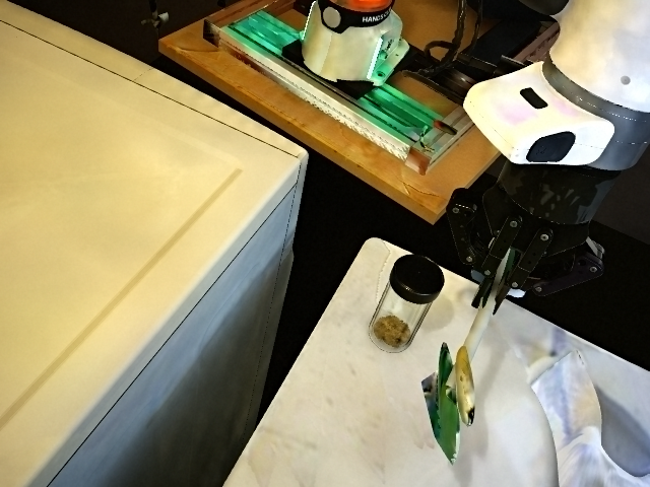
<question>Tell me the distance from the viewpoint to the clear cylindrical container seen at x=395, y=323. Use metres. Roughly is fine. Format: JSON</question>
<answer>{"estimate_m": 0.67}</answer>
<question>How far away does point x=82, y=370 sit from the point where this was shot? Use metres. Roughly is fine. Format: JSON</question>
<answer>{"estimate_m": 0.54}</answer>
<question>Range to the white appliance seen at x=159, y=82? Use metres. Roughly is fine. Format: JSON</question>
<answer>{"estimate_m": 0.80}</answer>
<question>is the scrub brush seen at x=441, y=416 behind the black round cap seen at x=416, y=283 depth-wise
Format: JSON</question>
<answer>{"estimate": false}</answer>
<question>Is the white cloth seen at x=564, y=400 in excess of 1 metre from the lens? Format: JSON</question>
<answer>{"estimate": false}</answer>
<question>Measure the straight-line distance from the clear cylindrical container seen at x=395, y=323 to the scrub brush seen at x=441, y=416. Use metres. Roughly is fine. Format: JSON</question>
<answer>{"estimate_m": 0.14}</answer>
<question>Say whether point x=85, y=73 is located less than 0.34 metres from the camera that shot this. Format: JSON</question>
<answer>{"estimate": false}</answer>
